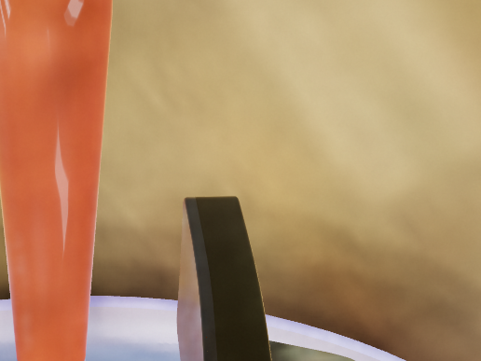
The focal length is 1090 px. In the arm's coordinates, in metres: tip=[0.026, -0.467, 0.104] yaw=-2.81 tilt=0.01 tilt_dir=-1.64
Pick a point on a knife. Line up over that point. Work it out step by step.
Knife: pixel (42, 187)
Where the gripper would land: (68, 172)
Gap right in the picture ≈ -0.004 m
Gap up in the picture ≈ -0.003 m
Picture right, in the arm's axes = (cos(yaw), sin(yaw)) = (cos(-2.81), sin(-2.81)) = (-0.946, -0.326)
Picture up, in the arm's axes = (-sin(yaw), cos(yaw)) = (0.326, -0.946)
Move = gap right * picture right + gap up * picture up = -0.004 * (-0.946, -0.326) + (-0.003) * (0.326, -0.946) = (0.003, 0.004) m
New position = tip + move = (0.026, -0.467) + (0.003, 0.004) = (0.029, -0.463) m
Length of the move = sqrt(0.003^2 + 0.004^2) = 0.005 m
Lined up to begin with (within 0.02 m)? 0.005 < 0.02, so yes
